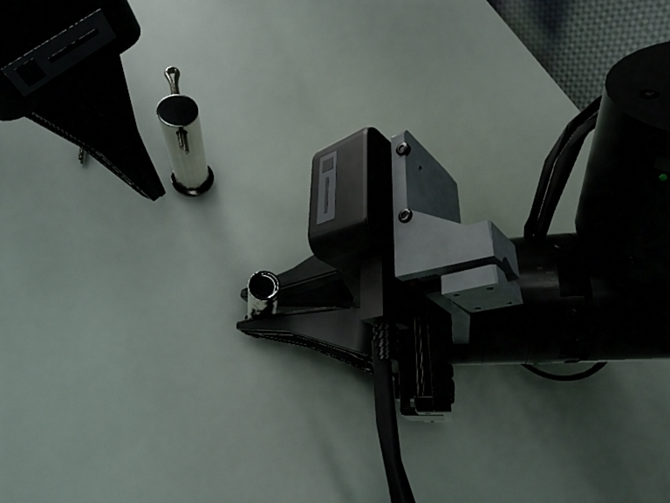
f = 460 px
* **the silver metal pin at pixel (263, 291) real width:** 0.5 in
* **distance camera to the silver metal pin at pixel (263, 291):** 7.8 in
